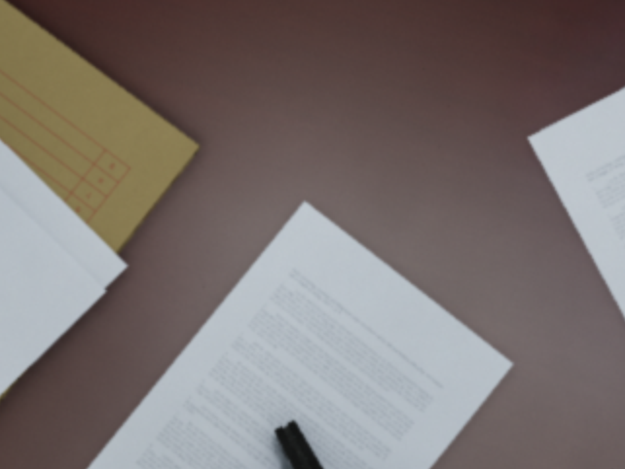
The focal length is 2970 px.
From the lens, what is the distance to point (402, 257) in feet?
7.824

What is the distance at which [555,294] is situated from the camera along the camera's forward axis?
7.816 feet

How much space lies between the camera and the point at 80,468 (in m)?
2.344

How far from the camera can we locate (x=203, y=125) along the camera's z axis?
7.879 ft

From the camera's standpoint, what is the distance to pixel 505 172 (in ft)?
7.878

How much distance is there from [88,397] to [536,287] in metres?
0.368

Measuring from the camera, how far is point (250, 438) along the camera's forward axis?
235.0cm

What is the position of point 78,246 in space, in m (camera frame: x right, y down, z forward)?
(-0.186, 0.009, 2.364)

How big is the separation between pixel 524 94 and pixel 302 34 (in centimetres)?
18.7

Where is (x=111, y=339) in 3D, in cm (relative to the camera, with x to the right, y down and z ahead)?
(-15.9, 8.4, 236.5)

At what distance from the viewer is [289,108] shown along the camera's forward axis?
240.6cm

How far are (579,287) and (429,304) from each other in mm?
122

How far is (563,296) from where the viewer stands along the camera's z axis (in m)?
2.382

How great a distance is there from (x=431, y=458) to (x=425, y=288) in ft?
0.448
